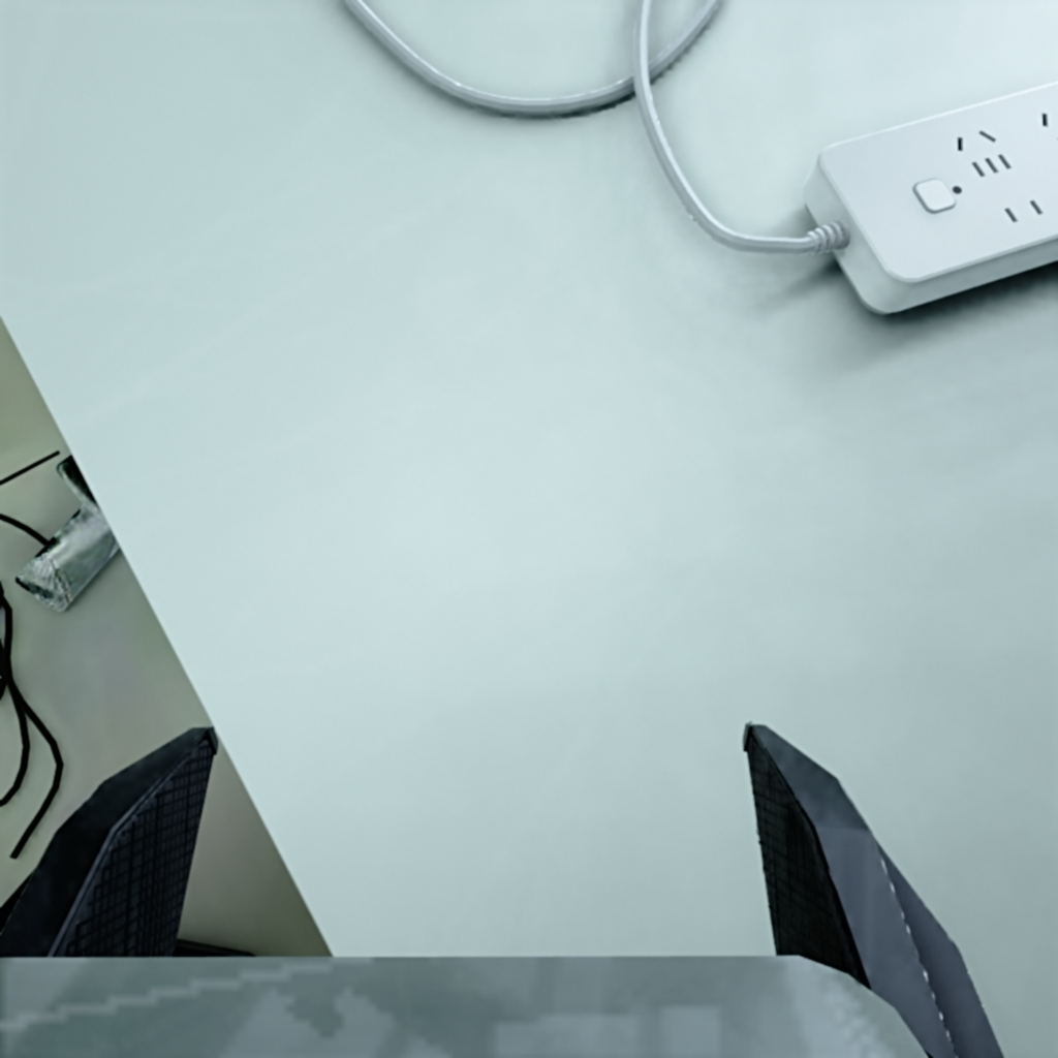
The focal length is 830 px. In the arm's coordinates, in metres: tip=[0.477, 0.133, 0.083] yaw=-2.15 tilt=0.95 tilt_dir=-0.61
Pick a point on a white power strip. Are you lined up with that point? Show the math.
White power strip: pixel (941, 172)
Going straight down, the gripper lands at: (487, 774)
Offset right in the image ≈ 0.171 m
Offset up in the image ≈ 0.221 m
Image right, in the arm's axes = (cos(yaw), sin(yaw)) = (cos(-2.15), sin(-2.15)) = (-0.547, -0.837)
Image up, in the arm's axes = (-sin(yaw), cos(yaw)) = (0.837, -0.547)
Move = offset right * image right + offset up * image up = 0.171 * (-0.547, -0.837) + 0.221 * (0.837, -0.547) = (0.091, -0.264) m
Goal = tip + move = (0.477, 0.133) + (0.091, -0.264) = (0.568, -0.131) m
Distance to move = sqrt(0.091^2 + (-0.264)^2) = 0.279 m
Lined up (within 0.02 m)? 0.279 >= 0.02, so no
